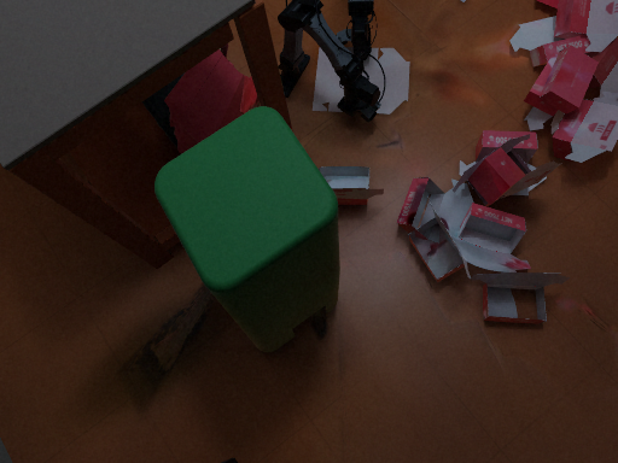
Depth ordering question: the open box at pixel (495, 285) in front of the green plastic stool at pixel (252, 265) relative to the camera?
no

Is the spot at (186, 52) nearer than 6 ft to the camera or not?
yes

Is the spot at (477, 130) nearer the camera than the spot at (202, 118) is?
no

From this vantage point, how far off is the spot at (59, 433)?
roughly 5.4 ft

